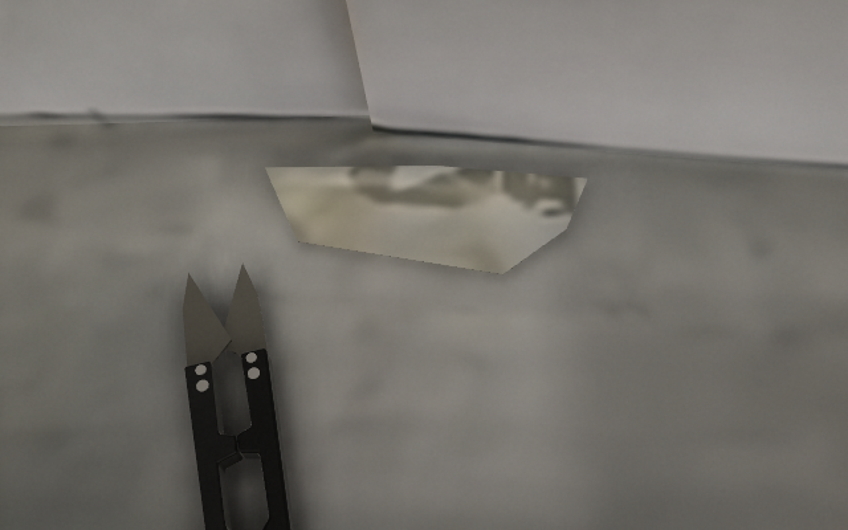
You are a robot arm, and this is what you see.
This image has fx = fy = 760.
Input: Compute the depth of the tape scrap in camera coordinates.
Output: 264 mm
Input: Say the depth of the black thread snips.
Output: 213 mm
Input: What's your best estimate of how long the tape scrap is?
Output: 100 mm
